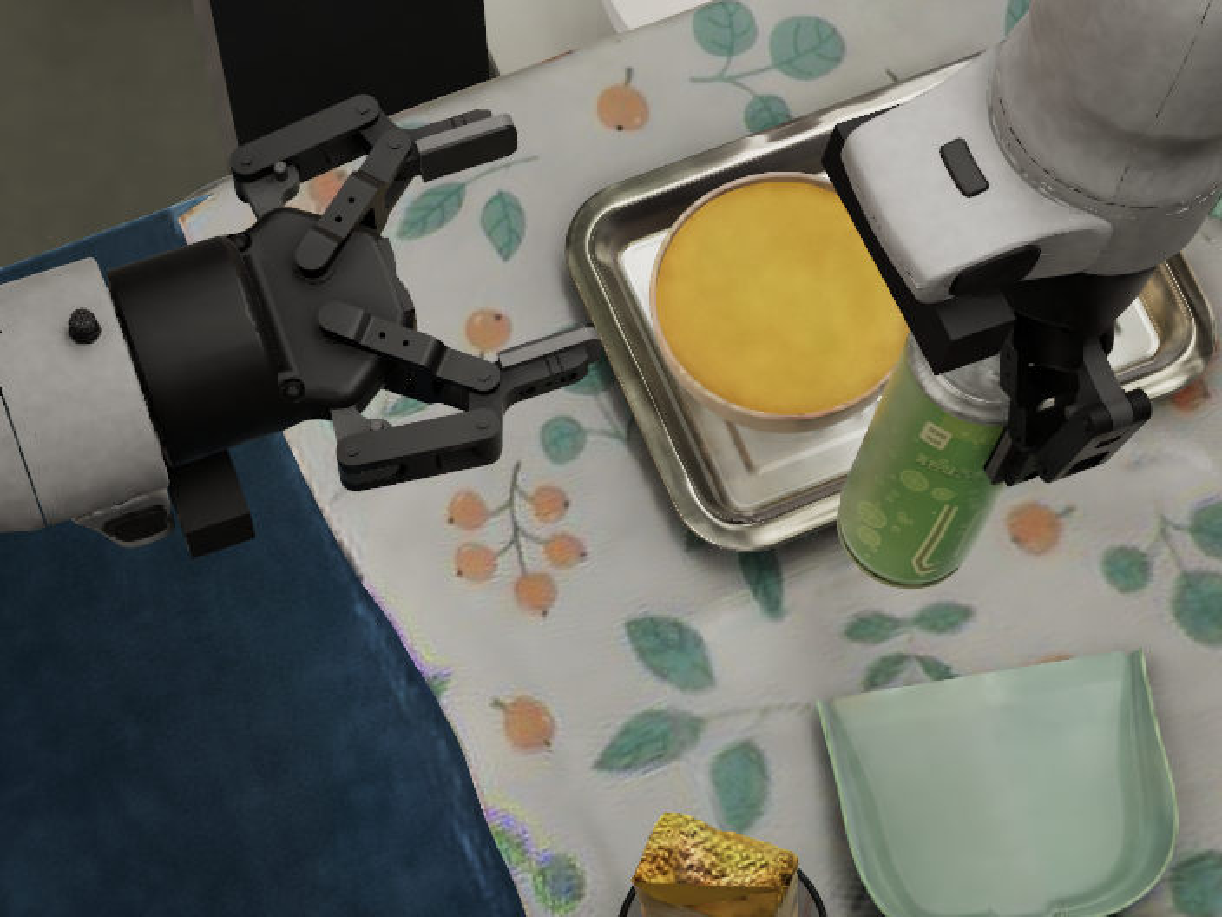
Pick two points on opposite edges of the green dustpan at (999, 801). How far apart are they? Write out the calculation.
True span ≈ 13.7 cm
Edges: (845, 827), (1171, 774)
Span in pixels = √((1171 - 845)² + (827 - 774)²) = 330 px
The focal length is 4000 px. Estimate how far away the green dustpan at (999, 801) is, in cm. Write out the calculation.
Distance = focal length × true span / span in pixels = 4000 × 13.7 / 330 = 166.1 cm
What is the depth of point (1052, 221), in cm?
132.8
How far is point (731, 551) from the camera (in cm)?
171.6
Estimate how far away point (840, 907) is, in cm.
165.3
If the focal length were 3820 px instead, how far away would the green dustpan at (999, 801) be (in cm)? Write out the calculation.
Distance = focal length × true span / span in pixels = 3820 × 13.7 / 330 = 158.6 cm
